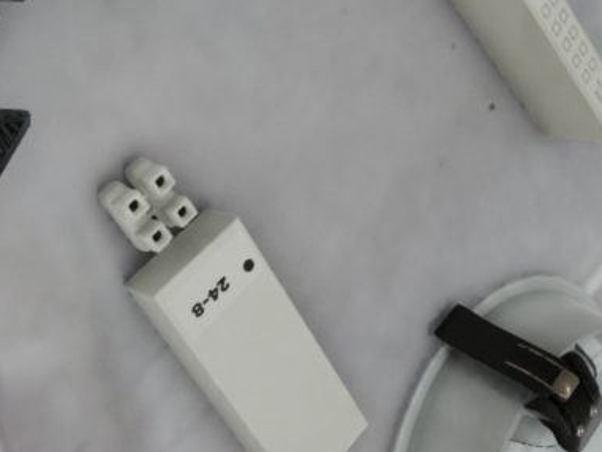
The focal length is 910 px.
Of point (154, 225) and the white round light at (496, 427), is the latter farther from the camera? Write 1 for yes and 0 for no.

1

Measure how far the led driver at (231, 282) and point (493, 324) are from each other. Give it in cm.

~12.6cm

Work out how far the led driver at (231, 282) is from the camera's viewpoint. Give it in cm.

~27.4cm

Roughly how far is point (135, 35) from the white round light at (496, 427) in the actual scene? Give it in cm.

~19.3cm

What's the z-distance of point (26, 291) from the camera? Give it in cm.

~25.5cm

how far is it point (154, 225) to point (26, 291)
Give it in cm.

~3.8cm

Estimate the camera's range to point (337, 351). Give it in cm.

~33.1cm

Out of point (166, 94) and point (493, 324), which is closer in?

point (166, 94)

